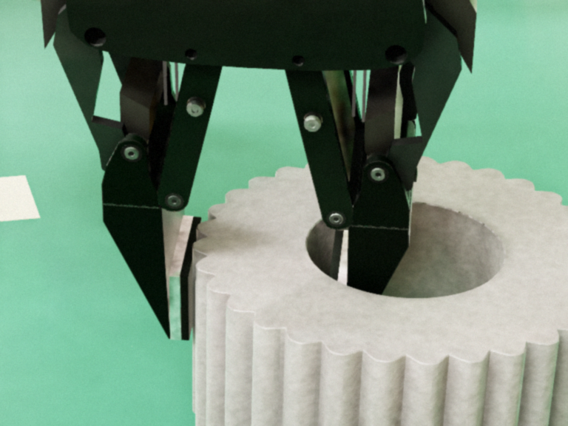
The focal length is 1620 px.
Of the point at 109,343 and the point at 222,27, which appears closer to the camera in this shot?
the point at 222,27

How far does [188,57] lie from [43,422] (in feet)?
0.480

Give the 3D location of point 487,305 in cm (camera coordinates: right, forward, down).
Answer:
(4.8, 38.6, 2.2)

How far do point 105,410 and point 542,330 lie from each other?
0.135 m

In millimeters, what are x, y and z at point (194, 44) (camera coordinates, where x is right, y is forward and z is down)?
(-19, 336, -35)

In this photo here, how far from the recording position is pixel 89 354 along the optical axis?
0.475 m

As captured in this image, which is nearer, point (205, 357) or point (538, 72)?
point (205, 357)

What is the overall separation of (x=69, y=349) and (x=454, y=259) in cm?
12.0

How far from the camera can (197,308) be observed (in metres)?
0.403

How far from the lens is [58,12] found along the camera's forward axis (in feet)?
1.184

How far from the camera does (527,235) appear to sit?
41.7 cm

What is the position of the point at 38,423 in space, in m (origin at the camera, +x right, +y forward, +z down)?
(-0.067, 0.444, 0.058)

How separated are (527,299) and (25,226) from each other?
21.3 centimetres

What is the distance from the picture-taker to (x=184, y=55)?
33.8 cm

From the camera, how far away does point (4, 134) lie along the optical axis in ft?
1.992

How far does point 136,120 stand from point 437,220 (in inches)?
3.82

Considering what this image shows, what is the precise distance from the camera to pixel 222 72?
0.667m

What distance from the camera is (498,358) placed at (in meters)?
0.368

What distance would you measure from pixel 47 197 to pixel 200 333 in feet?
0.567

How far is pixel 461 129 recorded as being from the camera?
62.5cm

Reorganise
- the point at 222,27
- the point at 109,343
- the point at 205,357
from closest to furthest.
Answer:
the point at 222,27
the point at 205,357
the point at 109,343

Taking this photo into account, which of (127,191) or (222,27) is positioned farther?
(127,191)

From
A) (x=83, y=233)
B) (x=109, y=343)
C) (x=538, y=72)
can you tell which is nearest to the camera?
(x=109, y=343)
